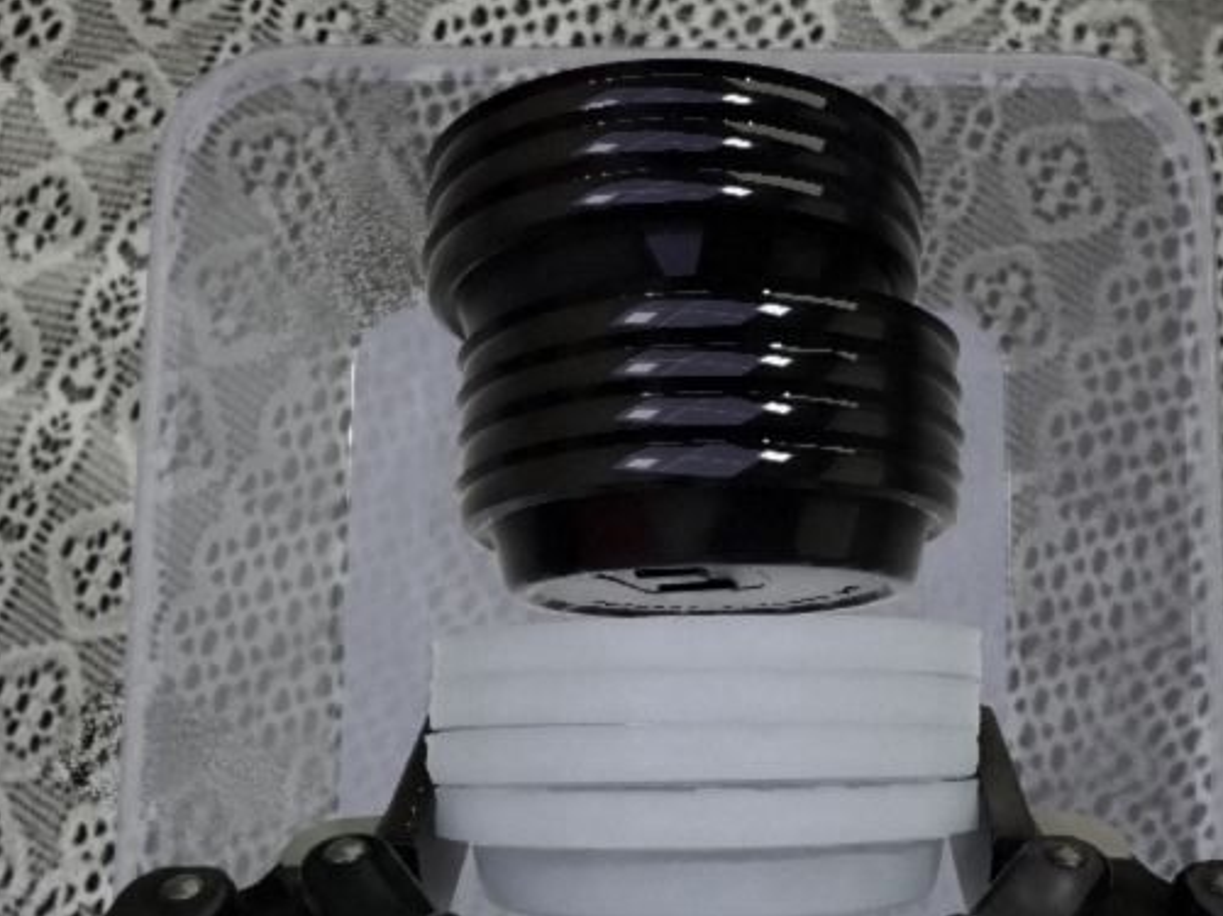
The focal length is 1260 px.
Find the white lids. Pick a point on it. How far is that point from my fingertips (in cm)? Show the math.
Where the fingertips would meet: at (709, 730), depth: about 21.1 cm
White lids: at (726, 797), depth: about 15.1 cm
Forward = object depth - fingertip depth = 15.1 - 21.1 = -6.0 cm
Right of the fingertips: about 0.3 cm
Down from the fingertips: about 0.4 cm
Straight-line distance = sqrt(forward^2 + right^2 + down^2) = sqrt((-6.0)^2 + 0.3^2 + 0.4^2) = 6.0 cm
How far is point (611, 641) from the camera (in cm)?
15.4
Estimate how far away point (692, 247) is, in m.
0.177
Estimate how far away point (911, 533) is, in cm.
19.2
